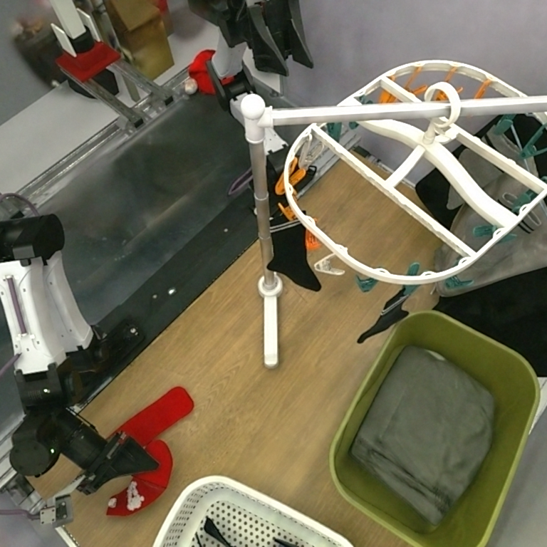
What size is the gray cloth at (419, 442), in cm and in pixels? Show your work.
Physical span: about 27.1 cm
Endpoints: (390, 491), (462, 370)
Span in pixels = sqrt((462 - 390)^2 + (491 - 370)^2) = 141 px
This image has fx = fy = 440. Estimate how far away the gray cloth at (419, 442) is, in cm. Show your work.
Distance = focal length * physical span / span in pixels = 440 * 27.1 / 141 = 84.6 cm
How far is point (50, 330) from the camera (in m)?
0.72
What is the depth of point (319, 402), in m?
0.94
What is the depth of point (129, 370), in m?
0.98
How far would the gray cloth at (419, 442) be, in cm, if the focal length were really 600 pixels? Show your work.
Distance = focal length * physical span / span in pixels = 600 * 27.1 / 141 = 115.3 cm
